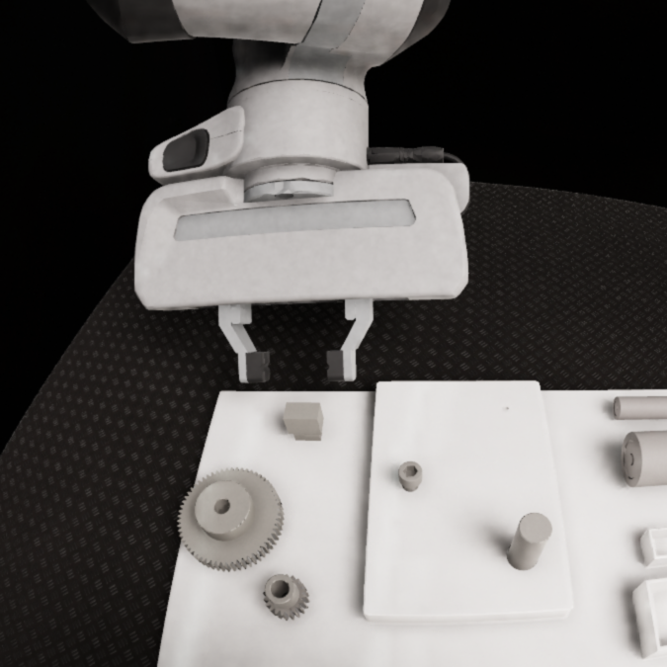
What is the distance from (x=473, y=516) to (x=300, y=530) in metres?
0.097

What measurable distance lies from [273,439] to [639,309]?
30.6cm

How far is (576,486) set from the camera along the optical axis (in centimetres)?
27.4

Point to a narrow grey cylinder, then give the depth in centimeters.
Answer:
(636, 409), 29.0 centimeters

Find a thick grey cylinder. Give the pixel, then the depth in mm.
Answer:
(650, 463), 246 mm

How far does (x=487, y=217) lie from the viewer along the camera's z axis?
492mm

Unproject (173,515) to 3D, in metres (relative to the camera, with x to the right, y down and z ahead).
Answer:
(-0.103, 0.110, 0.307)

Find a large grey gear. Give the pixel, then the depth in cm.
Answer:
[220,522], 27.0 cm

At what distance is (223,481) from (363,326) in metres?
0.119

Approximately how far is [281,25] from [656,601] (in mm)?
346

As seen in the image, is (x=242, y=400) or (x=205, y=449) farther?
(x=242, y=400)

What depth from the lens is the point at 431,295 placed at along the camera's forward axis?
28.4 cm

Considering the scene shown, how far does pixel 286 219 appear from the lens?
0.297m

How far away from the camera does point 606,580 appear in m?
0.230

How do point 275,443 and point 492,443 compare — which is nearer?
point 492,443

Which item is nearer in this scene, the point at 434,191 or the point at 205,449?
the point at 434,191

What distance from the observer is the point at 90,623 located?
260 mm

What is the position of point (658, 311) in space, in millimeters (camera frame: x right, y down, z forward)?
(266, -22, 376)

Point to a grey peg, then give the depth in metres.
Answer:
(540, 528), 0.213 metres

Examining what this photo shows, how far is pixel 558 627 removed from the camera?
0.716 ft

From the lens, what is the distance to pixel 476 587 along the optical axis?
0.231 m
